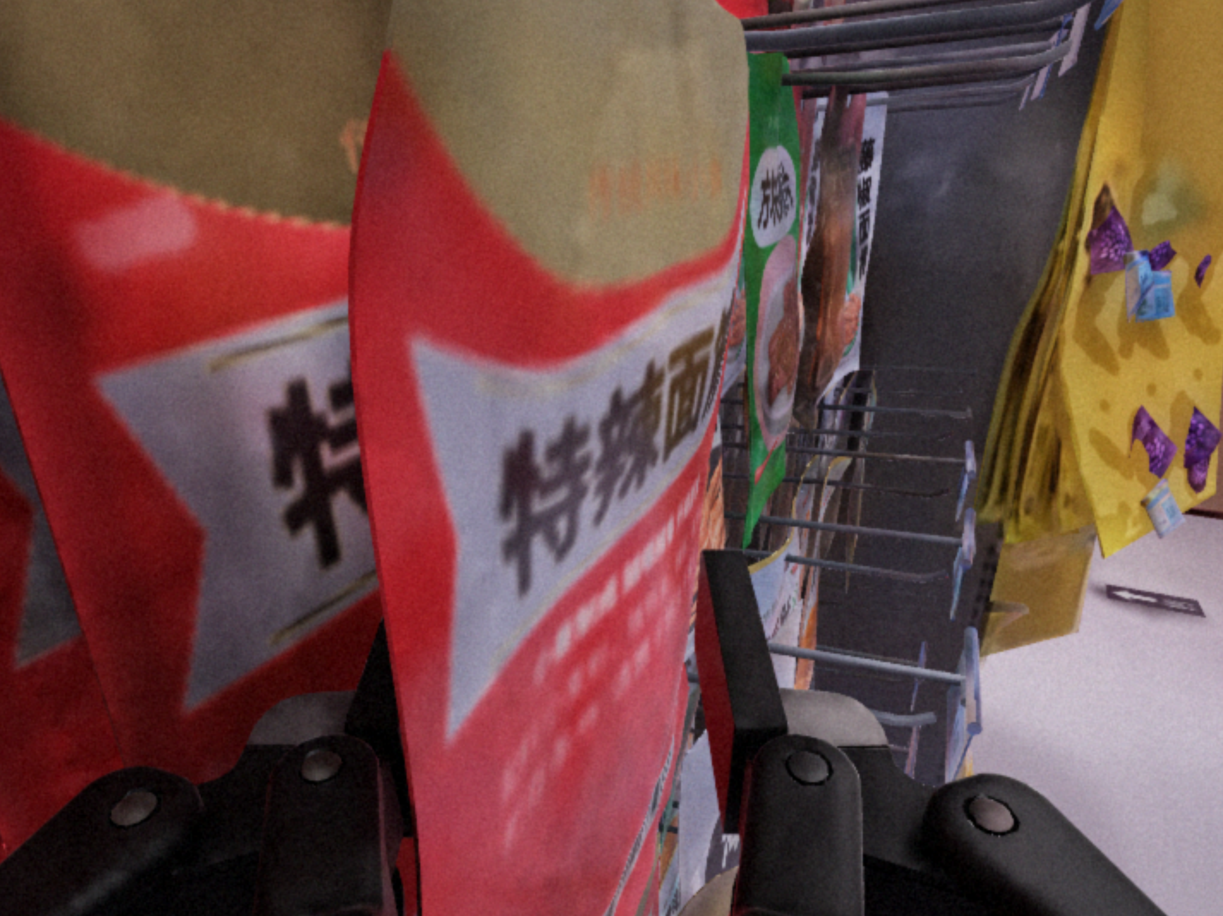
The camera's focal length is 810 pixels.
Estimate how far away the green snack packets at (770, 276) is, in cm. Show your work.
Physical size ≈ 25.2 cm
Edges: (769, 497), (772, 53)
Size in pixels = sqrt((772 - 769)^2 + (497 - 53)^2) = 444 px
Distance from the camera = focal length * physical size / size in pixels = 810 * 25.2 / 444 = 46.0 cm
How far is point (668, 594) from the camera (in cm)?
18.0
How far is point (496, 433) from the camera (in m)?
0.094
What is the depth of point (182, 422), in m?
0.099
